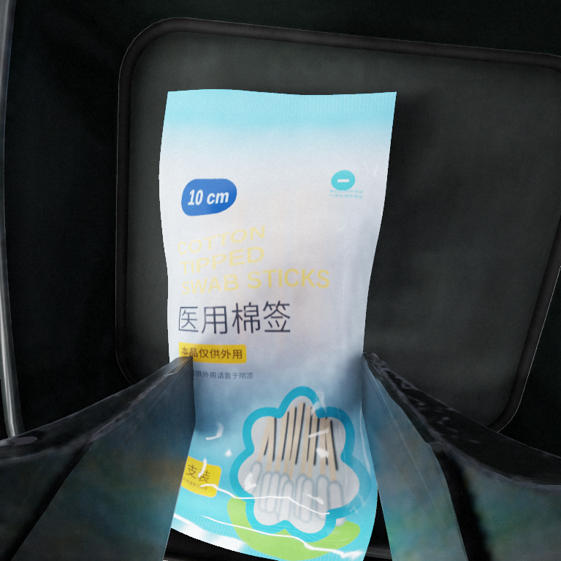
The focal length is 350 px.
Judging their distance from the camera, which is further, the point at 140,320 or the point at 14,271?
the point at 140,320

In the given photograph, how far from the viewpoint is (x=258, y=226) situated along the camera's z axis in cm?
13.0

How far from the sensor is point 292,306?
4.97 inches

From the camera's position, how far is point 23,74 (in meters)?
0.136

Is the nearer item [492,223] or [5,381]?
[5,381]

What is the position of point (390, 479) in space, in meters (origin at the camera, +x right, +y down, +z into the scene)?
(0.030, 0.055, 0.097)

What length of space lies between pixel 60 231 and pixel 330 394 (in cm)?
14.4

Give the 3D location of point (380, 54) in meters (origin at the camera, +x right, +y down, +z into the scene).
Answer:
(0.049, -0.112, 0.175)

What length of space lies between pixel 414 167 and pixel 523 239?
0.069m

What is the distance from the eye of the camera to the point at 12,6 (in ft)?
0.378

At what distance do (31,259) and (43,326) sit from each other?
3.1 centimetres

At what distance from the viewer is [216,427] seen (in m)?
0.128

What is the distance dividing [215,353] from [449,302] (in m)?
0.136

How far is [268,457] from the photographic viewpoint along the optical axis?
128 mm

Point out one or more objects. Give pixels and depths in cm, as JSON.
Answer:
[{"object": "plastic pouch", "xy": [282, 434], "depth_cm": 12.8}]

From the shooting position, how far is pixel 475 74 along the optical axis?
0.172 metres

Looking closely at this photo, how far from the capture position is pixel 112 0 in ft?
0.515
